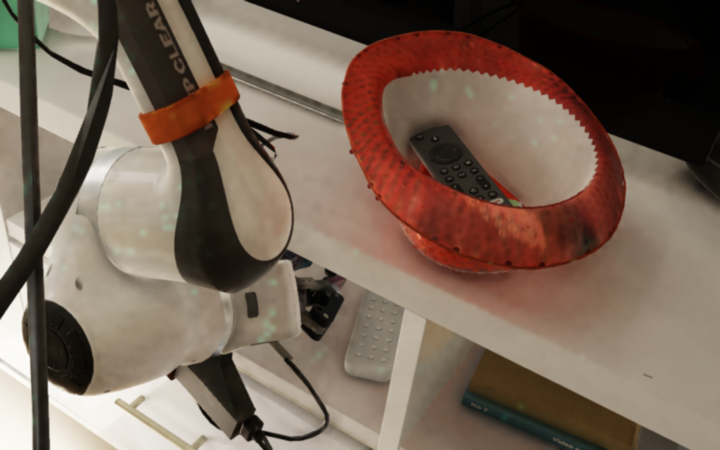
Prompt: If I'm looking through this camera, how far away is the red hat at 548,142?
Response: approximately 617 mm

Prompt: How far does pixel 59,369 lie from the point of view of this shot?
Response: approximately 506 mm

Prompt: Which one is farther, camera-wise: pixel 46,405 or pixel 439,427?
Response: pixel 439,427

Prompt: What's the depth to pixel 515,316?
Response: approximately 543 mm

